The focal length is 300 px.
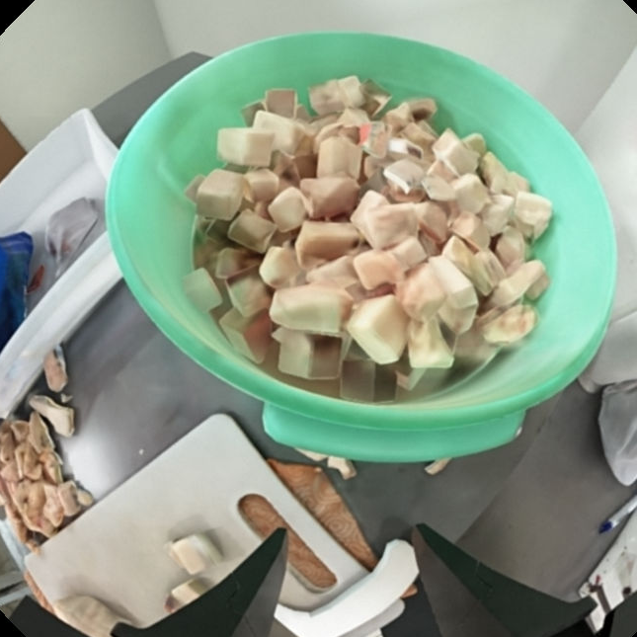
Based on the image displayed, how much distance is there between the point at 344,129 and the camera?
170 millimetres

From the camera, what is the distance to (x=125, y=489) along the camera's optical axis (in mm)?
188

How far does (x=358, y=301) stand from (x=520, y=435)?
0.657 ft

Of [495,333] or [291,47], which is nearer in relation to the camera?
[495,333]

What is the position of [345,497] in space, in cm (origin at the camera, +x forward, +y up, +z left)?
(19.9, -13.5, -1.9)

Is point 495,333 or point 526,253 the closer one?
point 495,333

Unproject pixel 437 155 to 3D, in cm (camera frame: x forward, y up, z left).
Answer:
(18.0, 11.6, -8.3)

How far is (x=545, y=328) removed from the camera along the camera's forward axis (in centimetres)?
13.9

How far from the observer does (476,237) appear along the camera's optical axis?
0.15 meters

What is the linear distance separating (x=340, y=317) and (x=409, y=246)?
0.04m

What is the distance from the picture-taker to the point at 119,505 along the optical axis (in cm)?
18.3

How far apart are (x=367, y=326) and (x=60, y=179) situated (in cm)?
49.2

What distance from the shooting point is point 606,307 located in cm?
9.2

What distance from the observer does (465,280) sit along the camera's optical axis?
0.355ft

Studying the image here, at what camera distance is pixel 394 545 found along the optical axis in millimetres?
169

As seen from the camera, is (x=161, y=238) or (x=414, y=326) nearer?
(x=414, y=326)

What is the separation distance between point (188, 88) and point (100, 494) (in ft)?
1.10
